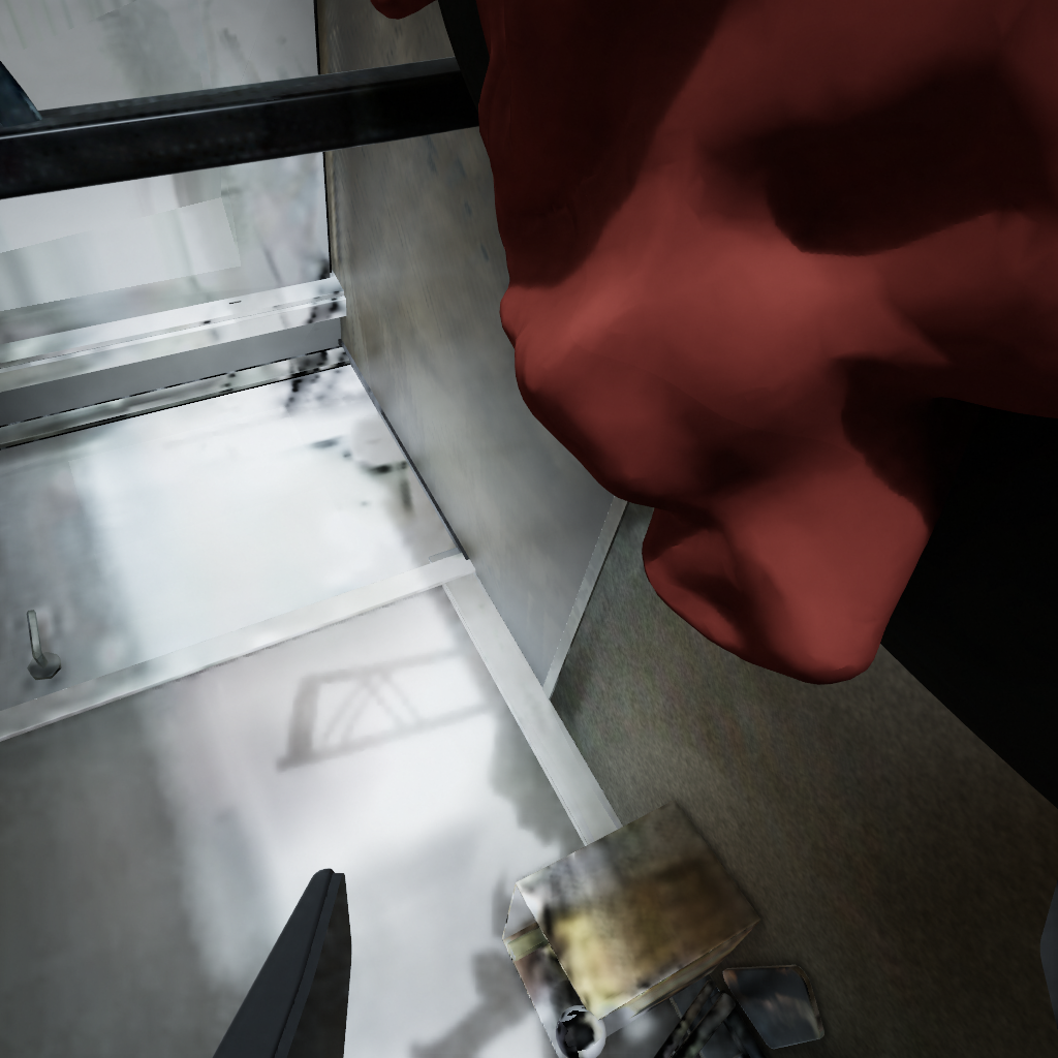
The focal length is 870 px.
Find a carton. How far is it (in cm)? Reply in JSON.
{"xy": [594, 910], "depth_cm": 133.9}
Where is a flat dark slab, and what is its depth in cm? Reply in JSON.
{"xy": [760, 995], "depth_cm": 139.6}
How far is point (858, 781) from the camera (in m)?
1.018
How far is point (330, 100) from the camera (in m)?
0.367
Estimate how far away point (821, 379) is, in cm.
12.3
